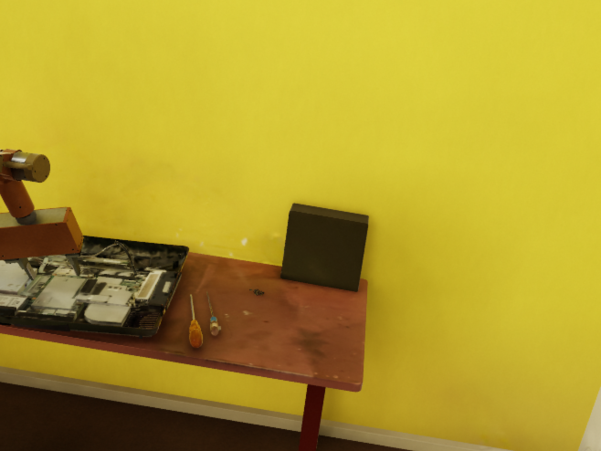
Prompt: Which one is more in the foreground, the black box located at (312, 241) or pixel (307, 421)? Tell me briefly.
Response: I'd say pixel (307, 421).

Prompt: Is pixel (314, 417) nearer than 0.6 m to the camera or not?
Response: No.

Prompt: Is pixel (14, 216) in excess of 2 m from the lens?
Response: No.

